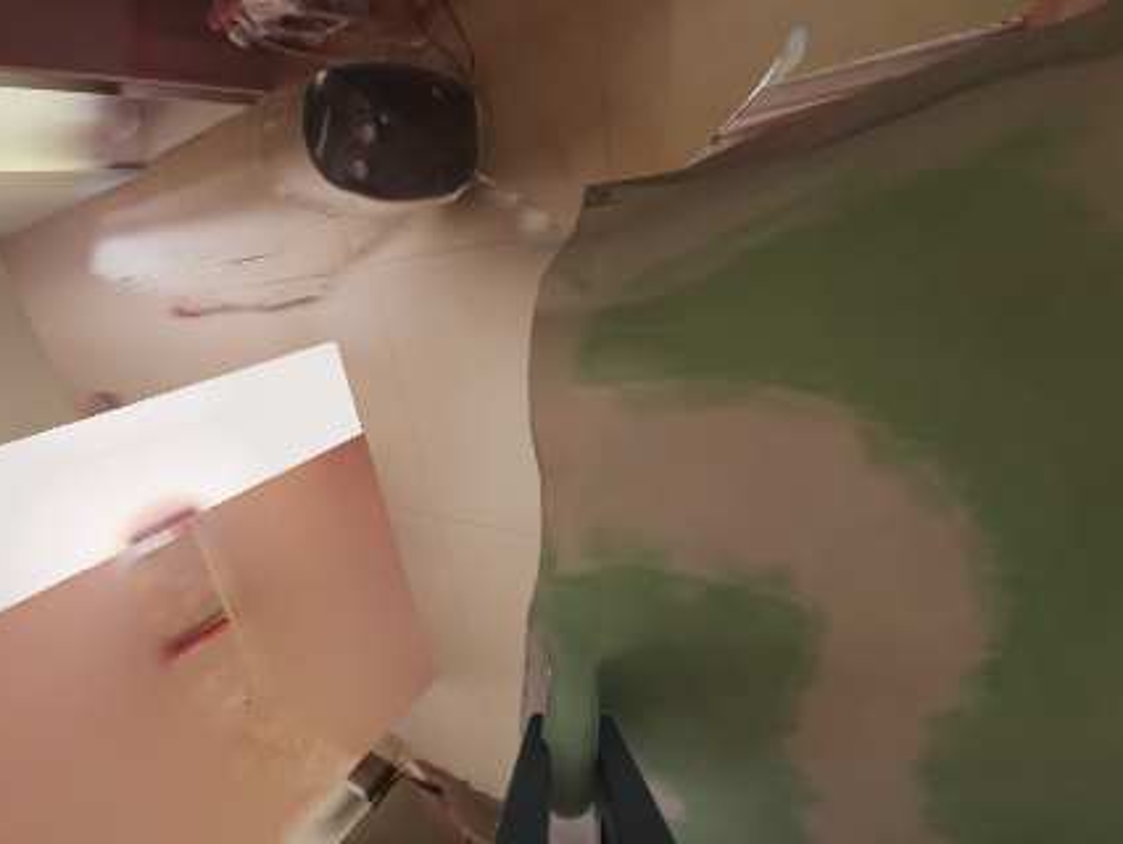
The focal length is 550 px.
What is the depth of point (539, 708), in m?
0.108
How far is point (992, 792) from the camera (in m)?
0.102
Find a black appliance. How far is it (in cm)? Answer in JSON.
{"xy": [362, 127], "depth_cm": 98.2}
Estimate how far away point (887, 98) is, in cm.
6.3
